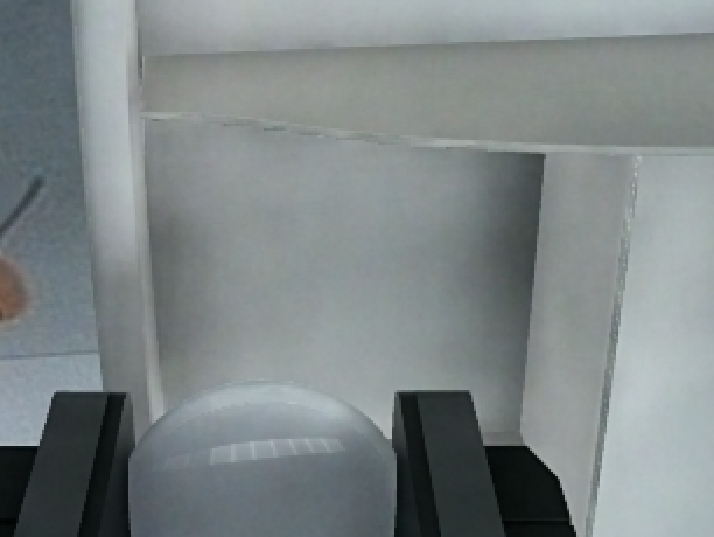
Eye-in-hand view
**camera to the point at [117, 201] distance pls
Answer in a sentence.**
The point at [117, 201] sits about 150 millimeters away.

**Distance from camera: which is greater, the point at [603, 337] or the point at [304, 281]? Tell me briefly.**
the point at [304, 281]

**Are the camera and the whitish rounded disc at pixel [302, 475] separated by more than 200 millimeters? Yes or no?**
no

**is the point at [647, 302] nearer to camera compared to the point at [124, 19]
Yes or no?**
no

